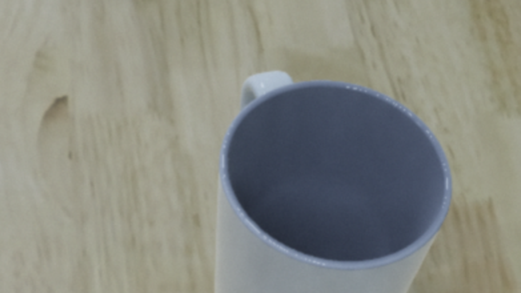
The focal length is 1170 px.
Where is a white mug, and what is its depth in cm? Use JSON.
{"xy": [339, 268], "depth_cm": 39.2}
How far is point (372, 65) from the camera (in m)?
0.62
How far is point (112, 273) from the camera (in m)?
0.53
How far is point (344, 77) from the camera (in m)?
0.61
